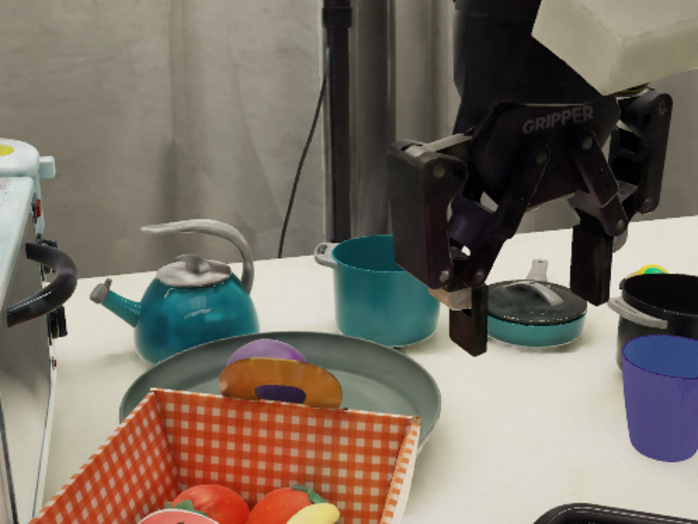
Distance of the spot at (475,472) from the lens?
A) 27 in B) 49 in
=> A) 27 in
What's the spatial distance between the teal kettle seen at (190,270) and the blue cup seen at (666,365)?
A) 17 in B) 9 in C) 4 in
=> A) 17 in
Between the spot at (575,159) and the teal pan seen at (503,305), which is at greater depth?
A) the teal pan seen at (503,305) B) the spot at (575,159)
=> A) the teal pan seen at (503,305)
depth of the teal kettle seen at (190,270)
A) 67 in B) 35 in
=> B) 35 in
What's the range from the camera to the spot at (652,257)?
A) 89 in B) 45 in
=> B) 45 in
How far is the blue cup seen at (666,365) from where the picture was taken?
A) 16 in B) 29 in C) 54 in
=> B) 29 in
